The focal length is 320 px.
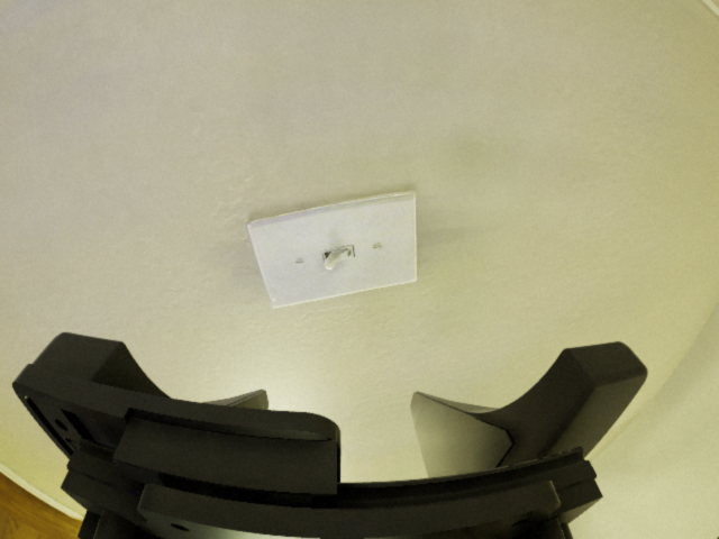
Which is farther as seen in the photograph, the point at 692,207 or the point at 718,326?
the point at 718,326

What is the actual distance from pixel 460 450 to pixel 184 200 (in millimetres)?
220

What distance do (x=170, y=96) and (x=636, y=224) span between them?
48.5 cm

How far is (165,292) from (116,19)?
21.5cm

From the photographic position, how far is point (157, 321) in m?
0.253

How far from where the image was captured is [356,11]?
0.157 meters

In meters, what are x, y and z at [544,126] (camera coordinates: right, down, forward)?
(0.150, -0.116, 0.216)

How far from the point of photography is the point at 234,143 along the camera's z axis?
0.190m

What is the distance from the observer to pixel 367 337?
30.6 cm

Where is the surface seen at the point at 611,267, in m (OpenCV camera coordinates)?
(0.322, -0.002, 0.328)

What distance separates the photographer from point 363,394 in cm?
35.9

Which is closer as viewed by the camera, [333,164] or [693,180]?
[333,164]

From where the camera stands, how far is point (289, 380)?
1.056 ft

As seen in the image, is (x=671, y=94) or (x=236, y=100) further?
(x=671, y=94)

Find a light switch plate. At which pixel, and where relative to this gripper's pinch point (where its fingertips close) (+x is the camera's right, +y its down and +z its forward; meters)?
(385, 262), offset (0.031, -0.070, 0.105)

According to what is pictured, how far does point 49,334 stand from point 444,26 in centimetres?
46.4

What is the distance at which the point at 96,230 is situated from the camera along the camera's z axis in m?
0.196

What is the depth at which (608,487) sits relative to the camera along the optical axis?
1035 millimetres
